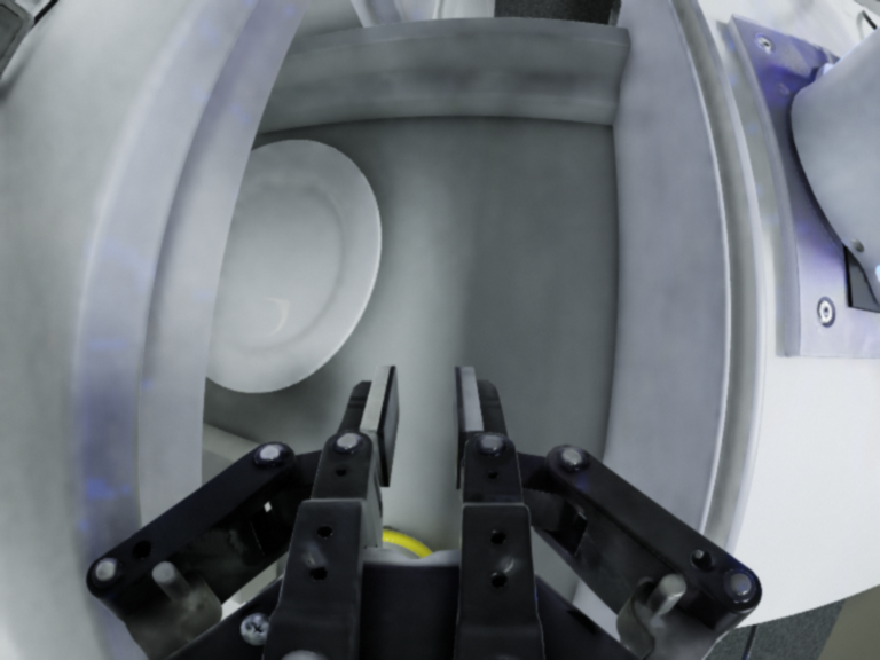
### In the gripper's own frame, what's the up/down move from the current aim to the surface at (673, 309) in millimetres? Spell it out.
twenty-five millimetres up

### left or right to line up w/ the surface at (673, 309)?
right

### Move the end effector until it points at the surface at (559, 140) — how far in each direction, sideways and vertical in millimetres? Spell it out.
eighty-eight millimetres right; ninety-six millimetres up

